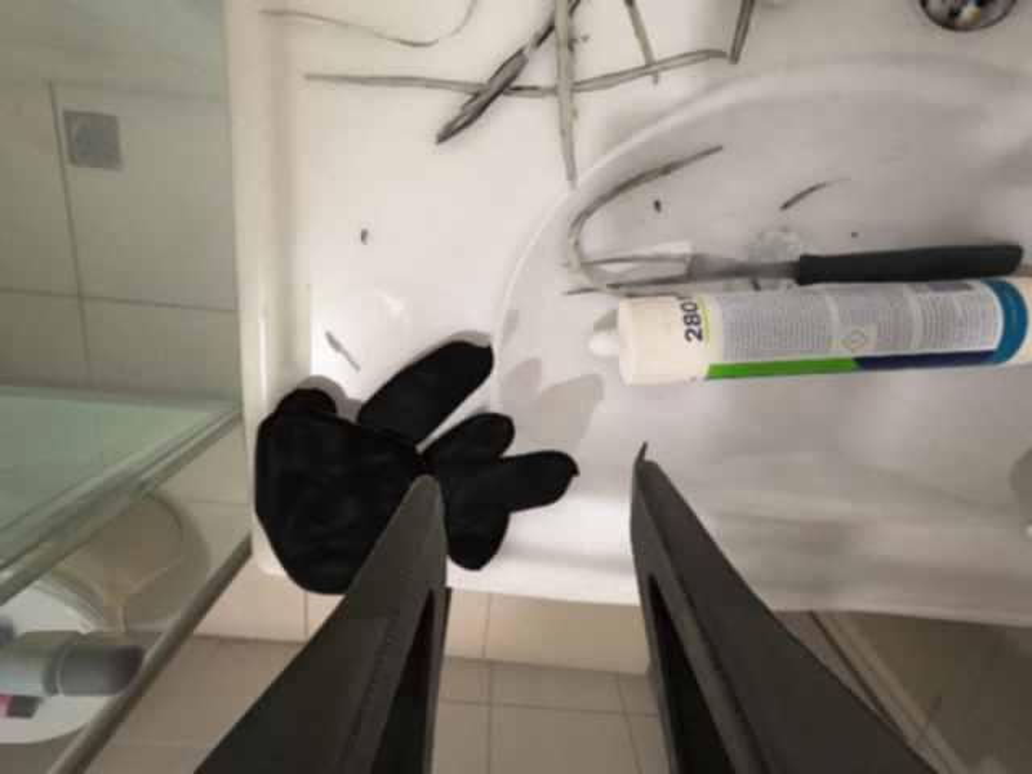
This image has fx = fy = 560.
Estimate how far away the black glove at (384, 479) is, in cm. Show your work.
Real span ≈ 12.4 cm
Edge pixels: (258, 518), (512, 441)
Apparent span = sqrt((512 - 258)^2 + (518 - 441)^2) = 265 px
Distance from the camera = focal length * real span / apparent span = 560 * 12.4 / 265 = 26.2 cm
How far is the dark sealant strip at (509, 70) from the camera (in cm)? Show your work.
Real span ≈ 6.5 cm
Edge pixels: (435, 146), (554, 25)
Apparent span = sqrt((554 - 435)^2 + (146 - 25)^2) = 170 px
Distance from the camera = focal length * real span / apparent span = 560 * 6.5 / 170 = 21.4 cm
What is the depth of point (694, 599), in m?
0.070
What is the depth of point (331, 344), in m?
0.254
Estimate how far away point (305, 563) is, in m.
0.265
